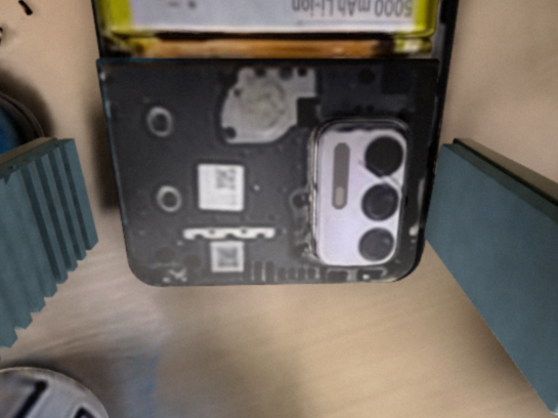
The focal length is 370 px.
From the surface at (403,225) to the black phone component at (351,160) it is 0.9 inches.
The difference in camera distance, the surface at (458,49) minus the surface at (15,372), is -0.9 inches.
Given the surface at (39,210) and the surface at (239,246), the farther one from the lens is the surface at (239,246).
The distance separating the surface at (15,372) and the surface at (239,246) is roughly 3.0 inches.
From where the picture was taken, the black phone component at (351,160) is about 3.1 inches away.
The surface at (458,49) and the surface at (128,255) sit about 3.5 inches from each other.
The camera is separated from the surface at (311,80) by 3.0 inches.
